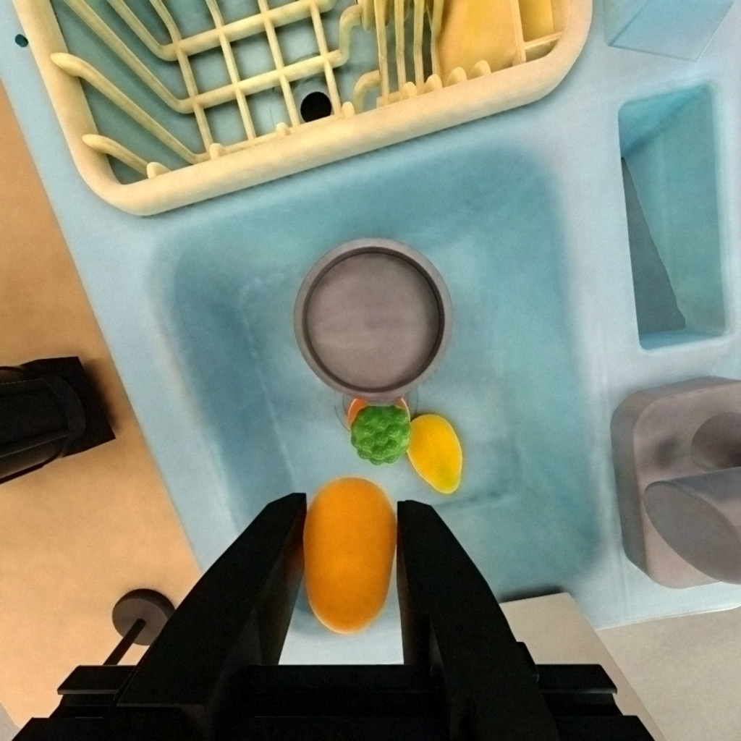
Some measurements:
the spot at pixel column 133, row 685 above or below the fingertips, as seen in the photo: below
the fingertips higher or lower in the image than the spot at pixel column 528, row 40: lower
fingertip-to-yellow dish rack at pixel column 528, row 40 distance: 20 centimeters
